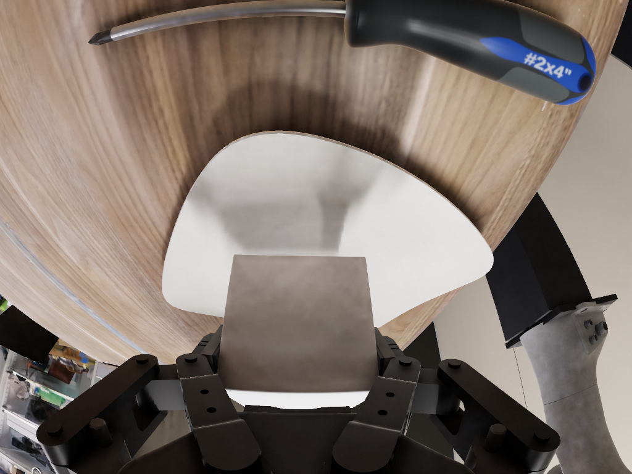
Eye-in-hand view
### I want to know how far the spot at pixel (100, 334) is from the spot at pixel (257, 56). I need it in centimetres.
53.1 cm or so.

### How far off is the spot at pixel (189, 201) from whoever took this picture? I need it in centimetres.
Estimated at 14.8 cm.

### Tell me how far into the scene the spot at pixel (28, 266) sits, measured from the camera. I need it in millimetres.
Looks like 239 mm.

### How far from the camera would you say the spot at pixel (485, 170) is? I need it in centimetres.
Estimated at 15.6 cm.

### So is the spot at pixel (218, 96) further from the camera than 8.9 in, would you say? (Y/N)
N

